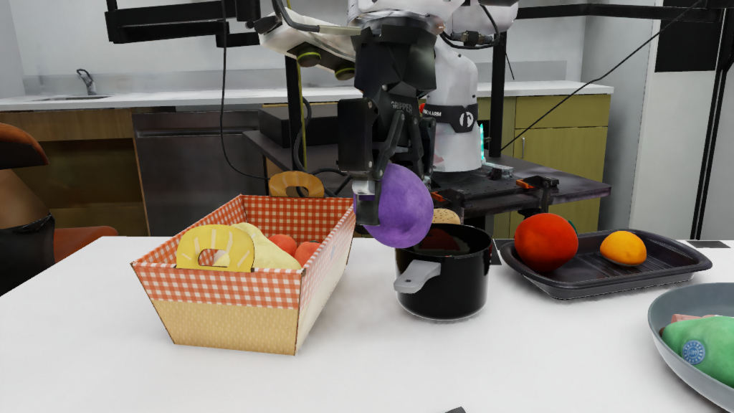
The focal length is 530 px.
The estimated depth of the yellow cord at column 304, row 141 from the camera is 115.0 centimetres.
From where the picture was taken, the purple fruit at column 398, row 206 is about 44.3 centimetres away.
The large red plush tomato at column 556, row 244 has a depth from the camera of 65.4 centimetres.
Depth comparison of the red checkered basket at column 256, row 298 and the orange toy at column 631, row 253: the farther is the orange toy.
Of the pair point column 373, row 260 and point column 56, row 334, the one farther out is point column 373, row 260.
